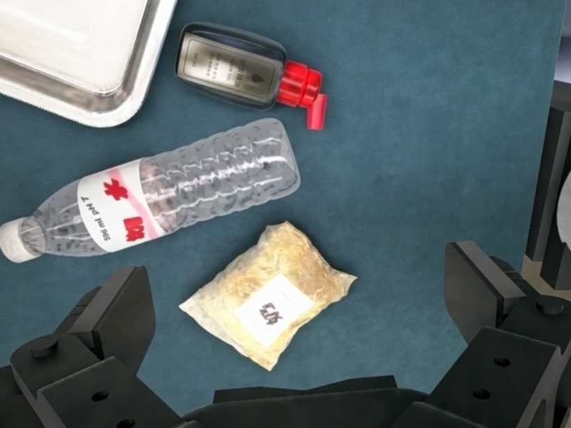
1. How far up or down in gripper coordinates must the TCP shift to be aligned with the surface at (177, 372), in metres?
0.232 down
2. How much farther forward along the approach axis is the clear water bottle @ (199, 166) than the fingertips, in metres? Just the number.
0.215
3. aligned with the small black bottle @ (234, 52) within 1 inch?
no
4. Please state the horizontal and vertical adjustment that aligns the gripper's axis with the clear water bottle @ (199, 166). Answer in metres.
0.065 to the left / 0.015 down
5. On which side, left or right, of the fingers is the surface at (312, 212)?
right
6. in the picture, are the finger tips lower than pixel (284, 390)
no
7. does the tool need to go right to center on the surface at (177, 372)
no
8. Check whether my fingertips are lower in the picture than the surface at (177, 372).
no
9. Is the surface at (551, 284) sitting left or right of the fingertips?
right
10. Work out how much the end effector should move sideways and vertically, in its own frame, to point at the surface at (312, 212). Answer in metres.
0.018 to the right / 0.070 down
